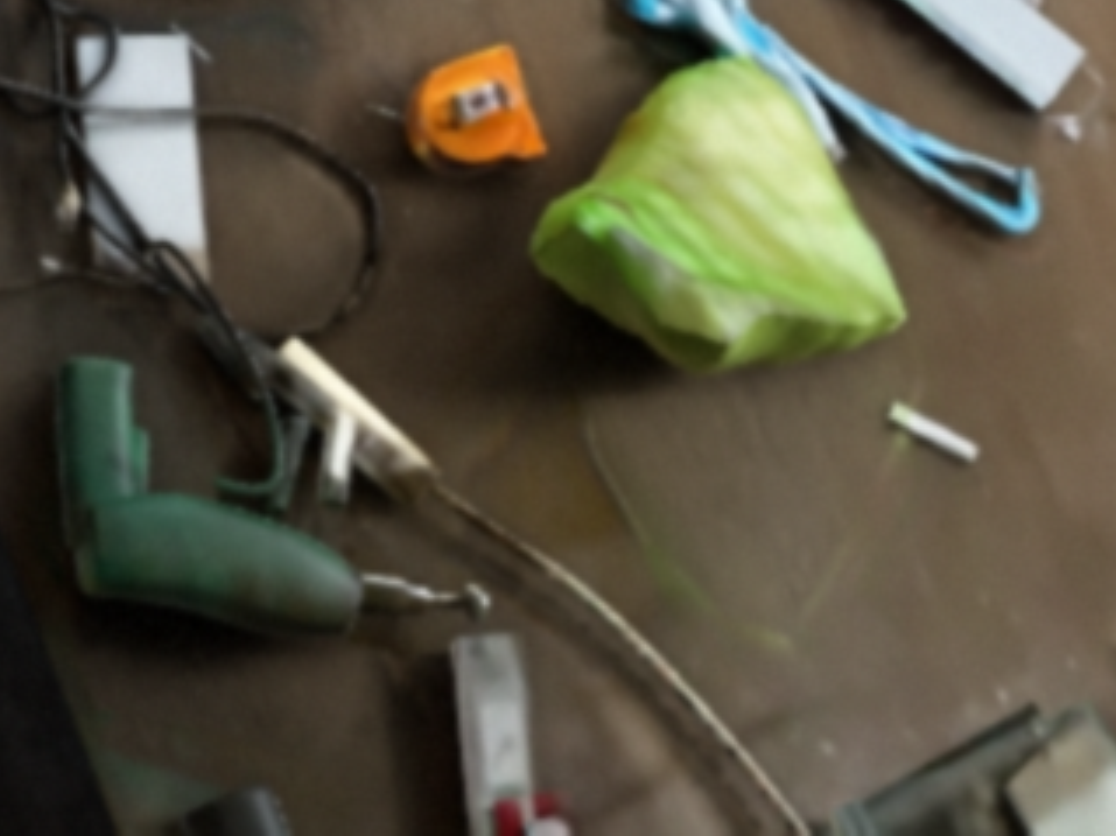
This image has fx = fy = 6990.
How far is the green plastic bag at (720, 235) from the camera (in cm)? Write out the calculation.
Physical size ~ 20.3 cm
Edge pixels: (617, 133), (837, 352)
Size in the image = sqrt((837 - 617)**2 + (352 - 133)**2) = 310 px
Depth = focal length * physical size / size in the image = 6990 * 20.3 / 310 = 457.7 cm
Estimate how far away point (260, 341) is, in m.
4.432
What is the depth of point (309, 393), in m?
4.407
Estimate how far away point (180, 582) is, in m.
4.329
